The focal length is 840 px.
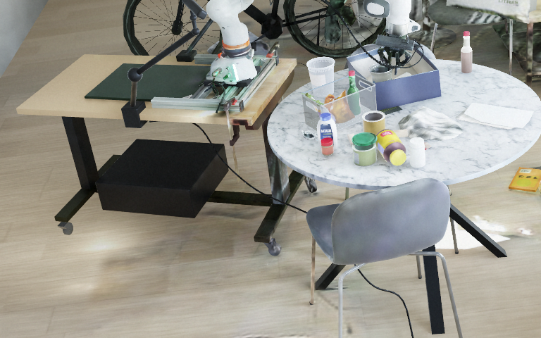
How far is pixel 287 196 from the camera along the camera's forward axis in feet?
12.97

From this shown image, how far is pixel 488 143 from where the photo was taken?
115.73 inches

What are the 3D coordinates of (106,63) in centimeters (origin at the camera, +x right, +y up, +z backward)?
(-81.6, 52.6, -415.2)

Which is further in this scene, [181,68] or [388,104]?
[181,68]

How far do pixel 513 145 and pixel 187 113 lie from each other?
1359 mm

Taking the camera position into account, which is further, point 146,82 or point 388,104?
point 146,82

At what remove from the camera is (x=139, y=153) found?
4.21 meters

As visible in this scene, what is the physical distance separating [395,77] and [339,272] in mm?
848

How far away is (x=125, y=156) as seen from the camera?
4194 millimetres

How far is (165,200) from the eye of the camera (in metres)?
3.91

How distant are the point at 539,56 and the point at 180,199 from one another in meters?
2.34

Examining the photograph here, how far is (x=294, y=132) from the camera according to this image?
3.21m

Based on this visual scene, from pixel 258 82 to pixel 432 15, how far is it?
5.388 ft

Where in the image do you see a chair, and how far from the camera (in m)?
(383, 232), 2.772 m

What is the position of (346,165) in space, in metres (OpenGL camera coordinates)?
(0.268, 0.011, -2.934)

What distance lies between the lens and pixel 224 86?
364.0 cm

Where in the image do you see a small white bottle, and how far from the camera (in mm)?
(414, 158), 2841 mm

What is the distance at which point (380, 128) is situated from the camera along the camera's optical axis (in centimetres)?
308.0
